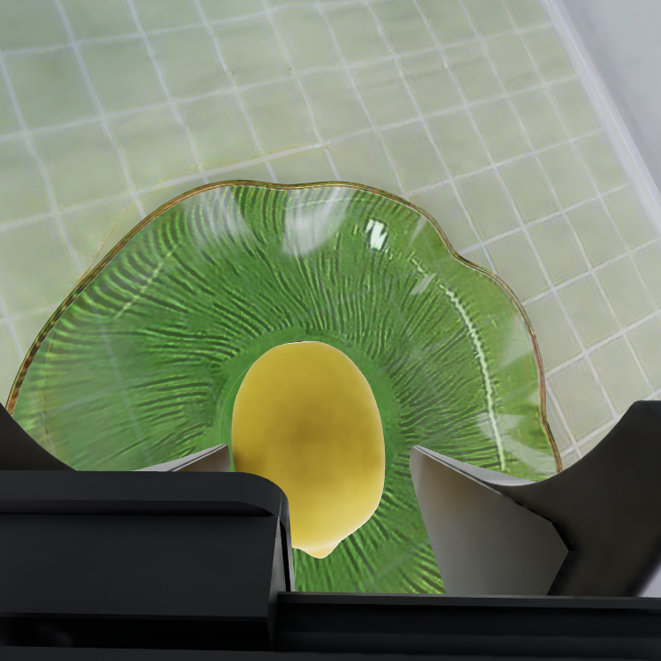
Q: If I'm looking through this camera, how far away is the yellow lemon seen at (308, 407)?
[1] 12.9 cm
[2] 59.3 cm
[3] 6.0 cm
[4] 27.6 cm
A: 1
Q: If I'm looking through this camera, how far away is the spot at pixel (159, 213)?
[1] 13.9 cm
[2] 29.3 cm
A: 1
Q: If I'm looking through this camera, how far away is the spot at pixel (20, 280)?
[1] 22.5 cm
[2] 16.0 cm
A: 2
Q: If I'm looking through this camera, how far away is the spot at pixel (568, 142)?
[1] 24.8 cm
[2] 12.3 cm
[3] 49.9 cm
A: 1
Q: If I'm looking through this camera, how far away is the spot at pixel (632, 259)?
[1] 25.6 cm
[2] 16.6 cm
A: 1
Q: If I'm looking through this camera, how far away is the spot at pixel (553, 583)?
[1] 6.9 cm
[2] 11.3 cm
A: 1
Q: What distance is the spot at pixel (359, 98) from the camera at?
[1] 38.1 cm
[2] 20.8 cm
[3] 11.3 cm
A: 2
